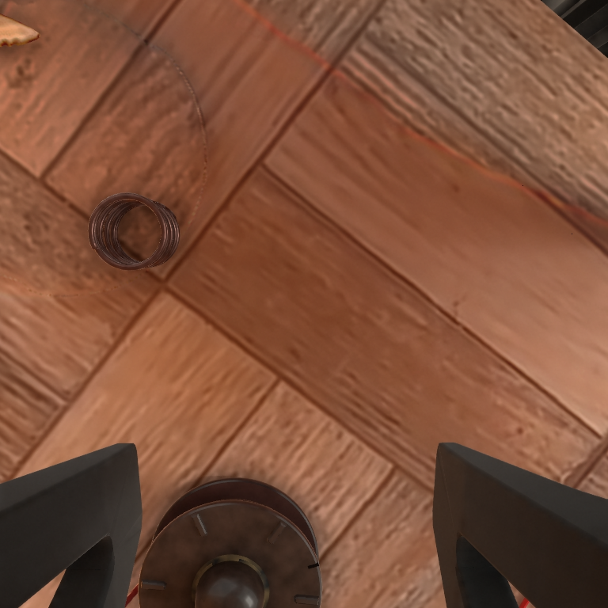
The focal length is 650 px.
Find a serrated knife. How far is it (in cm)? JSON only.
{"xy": [19, 32], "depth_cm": 20.0}
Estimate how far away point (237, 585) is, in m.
0.19
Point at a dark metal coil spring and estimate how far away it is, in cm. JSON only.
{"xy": [161, 256], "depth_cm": 19.6}
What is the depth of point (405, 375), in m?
0.22
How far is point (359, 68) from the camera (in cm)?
21.0
